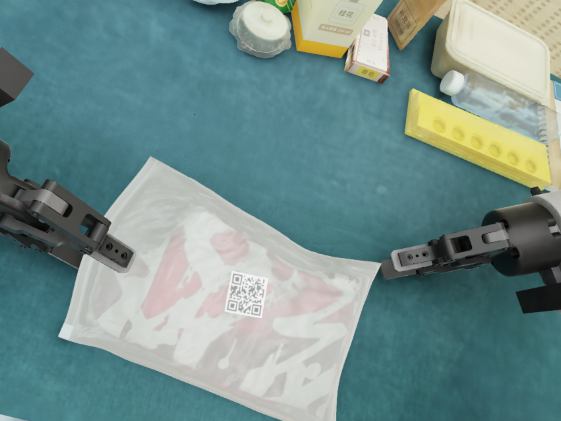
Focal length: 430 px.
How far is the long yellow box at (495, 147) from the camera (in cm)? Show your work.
Actual span ≈ 23.7 cm
Edge pixels: (407, 110), (549, 171)
Apparent span = √((549 − 407)² + (171 − 110)²) = 155 px
Distance = focal length × actual span / apparent span = 430 × 23.7 / 155 = 65.7 cm
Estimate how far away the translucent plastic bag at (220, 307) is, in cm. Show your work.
Actual span ≈ 16.8 cm
Edge pixels: (192, 384), (255, 217)
Apparent span = √((255 − 192)² + (384 − 217)²) = 178 px
Distance = focal length × actual span / apparent span = 430 × 16.8 / 178 = 40.6 cm
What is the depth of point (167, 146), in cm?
49.5
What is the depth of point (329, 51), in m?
0.610
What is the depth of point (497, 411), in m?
0.509
